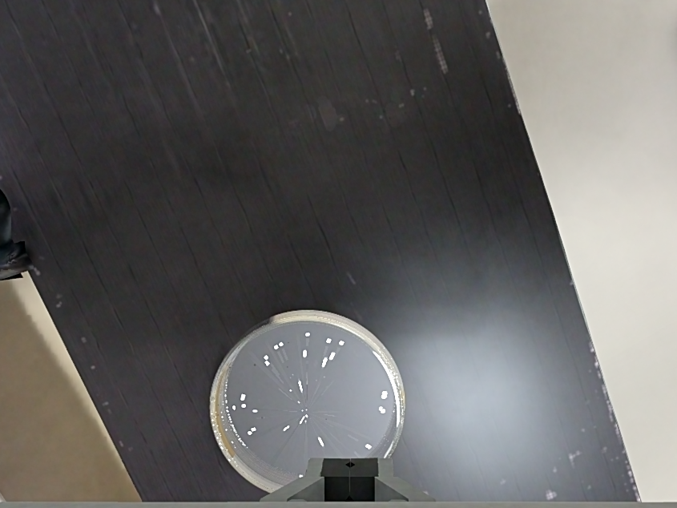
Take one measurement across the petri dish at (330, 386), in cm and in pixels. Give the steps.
Physical size ≈ 9.4 cm
Edge pixels: (211, 422), (397, 367)
Size in the image = √((397 − 211)² + (422 − 367)²) = 194 px
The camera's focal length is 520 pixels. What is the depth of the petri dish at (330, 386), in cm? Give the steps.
Depth = focal length × physical size / size in the image = 520 × 9.4 / 194 = 25.2 cm
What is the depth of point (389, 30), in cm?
24.0
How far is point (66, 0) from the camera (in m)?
0.24
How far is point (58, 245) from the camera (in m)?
0.26
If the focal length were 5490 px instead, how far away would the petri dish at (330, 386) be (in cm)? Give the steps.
Depth = focal length × physical size / size in the image = 5490 × 9.4 / 194 = 266.0 cm
